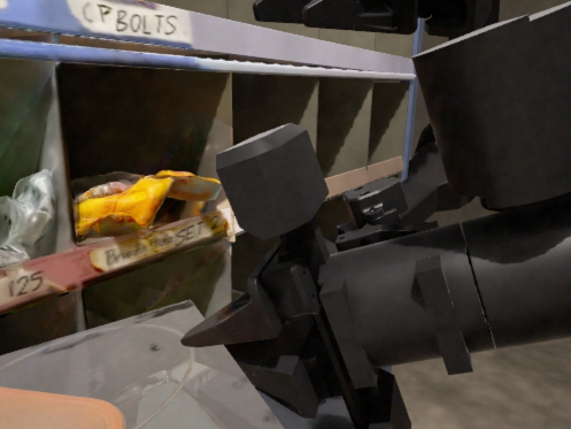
Between the surface at column 277, row 122 and the orange yellow parts bag located at column 121, row 215, the distance is 44 cm.
Going straight from the surface at column 400, row 193 to the surface at column 407, row 107 covers 97 cm.
The z-distance from the camera to the surface at column 407, row 107 is 117 cm.
Ranking the surface at column 182, row 263 and the orange yellow parts bag located at column 121, row 215 by depth, the farther comes out as the surface at column 182, row 263.
Given the surface at column 400, row 193 and the surface at column 275, row 260, the farther one from the lens is the surface at column 400, row 193.
Relative to the camera, the surface at column 247, row 22 sits at a depth of 83 cm.
